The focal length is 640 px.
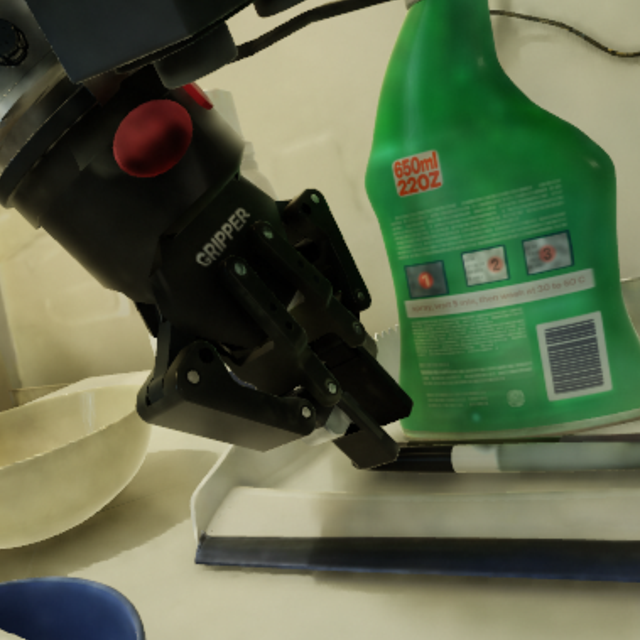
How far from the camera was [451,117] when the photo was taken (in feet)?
0.93

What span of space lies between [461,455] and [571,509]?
0.210 feet

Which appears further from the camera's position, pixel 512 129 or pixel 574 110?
pixel 574 110

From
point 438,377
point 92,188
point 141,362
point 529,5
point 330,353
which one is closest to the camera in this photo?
point 92,188

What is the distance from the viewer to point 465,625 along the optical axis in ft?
0.60

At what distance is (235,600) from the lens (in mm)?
221

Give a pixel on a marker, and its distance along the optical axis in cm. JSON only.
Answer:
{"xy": [634, 453], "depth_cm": 23.6}

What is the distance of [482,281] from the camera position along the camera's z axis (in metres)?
0.29

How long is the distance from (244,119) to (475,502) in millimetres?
597

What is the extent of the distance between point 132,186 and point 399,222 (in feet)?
0.46

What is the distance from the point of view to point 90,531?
31.1 centimetres

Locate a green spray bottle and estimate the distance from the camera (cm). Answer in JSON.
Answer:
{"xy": [519, 203], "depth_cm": 27.9}

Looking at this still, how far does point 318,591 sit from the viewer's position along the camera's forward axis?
0.705 feet

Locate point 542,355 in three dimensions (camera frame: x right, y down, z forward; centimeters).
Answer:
(9.9, 1.6, 28.7)

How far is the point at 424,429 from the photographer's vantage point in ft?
1.05

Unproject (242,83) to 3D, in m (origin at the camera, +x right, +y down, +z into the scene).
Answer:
(-0.085, -0.257, 0.721)

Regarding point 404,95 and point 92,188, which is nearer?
point 92,188

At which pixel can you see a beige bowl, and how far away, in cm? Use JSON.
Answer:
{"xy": [102, 431], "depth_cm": 29.4}

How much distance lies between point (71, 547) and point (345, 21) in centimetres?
55.9

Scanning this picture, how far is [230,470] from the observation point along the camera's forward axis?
0.956ft
